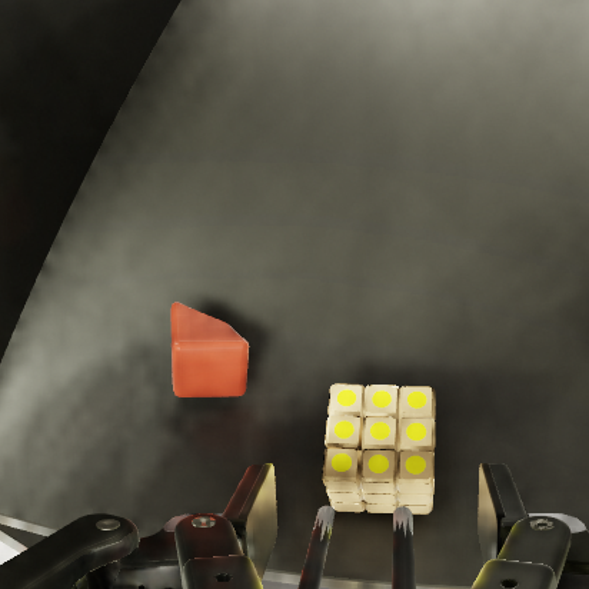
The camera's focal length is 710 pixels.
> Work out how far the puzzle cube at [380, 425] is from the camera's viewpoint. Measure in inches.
The camera is 7.8 in from the puzzle cube at [380, 425].
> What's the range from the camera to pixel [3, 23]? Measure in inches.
About 9.4 in from the camera.
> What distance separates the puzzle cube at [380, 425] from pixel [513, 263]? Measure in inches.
Estimated: 3.9 in.
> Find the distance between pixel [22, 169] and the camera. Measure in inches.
Looks like 10.5 in.
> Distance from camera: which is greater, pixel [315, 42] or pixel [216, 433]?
Probably pixel [315, 42].
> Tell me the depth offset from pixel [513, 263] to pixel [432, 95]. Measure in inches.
I'd say 2.4 in.
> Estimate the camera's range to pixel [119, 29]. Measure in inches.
Close to 13.0 in.
